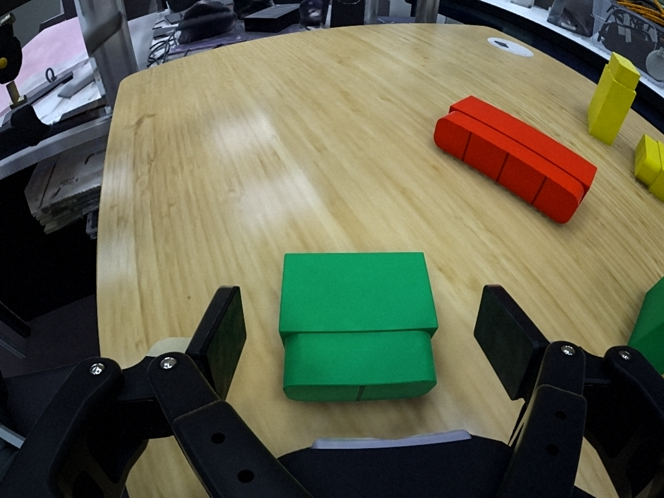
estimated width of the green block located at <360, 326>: 6.2 cm
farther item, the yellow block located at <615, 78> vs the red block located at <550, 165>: The yellow block
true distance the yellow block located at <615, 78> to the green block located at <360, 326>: 38.2 cm
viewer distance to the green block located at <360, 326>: 12.6 cm
